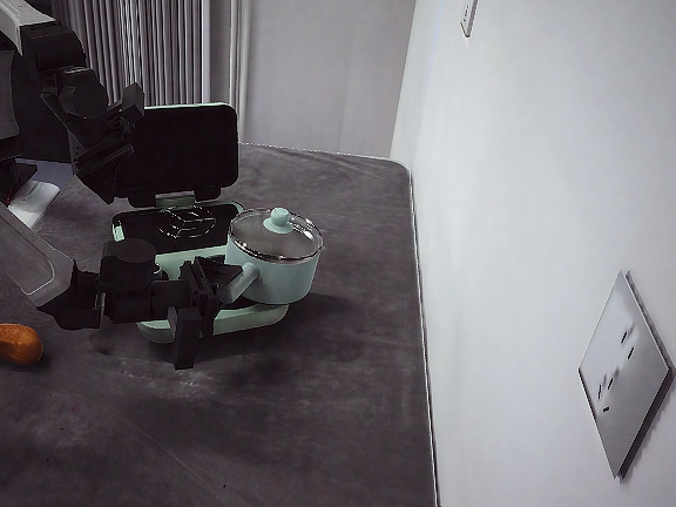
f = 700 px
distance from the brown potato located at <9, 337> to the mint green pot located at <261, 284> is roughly 39.2 cm
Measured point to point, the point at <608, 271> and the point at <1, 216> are 70.2 cm apart.
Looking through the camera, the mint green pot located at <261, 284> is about 111.9 cm away.
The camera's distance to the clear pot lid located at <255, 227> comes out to 113.4 cm.
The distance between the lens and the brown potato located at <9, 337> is 104.5 cm.
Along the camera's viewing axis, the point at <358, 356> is 116.9 cm out.
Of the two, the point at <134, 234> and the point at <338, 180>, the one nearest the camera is the point at <134, 234>.
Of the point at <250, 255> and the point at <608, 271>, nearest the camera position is the point at <608, 271>.
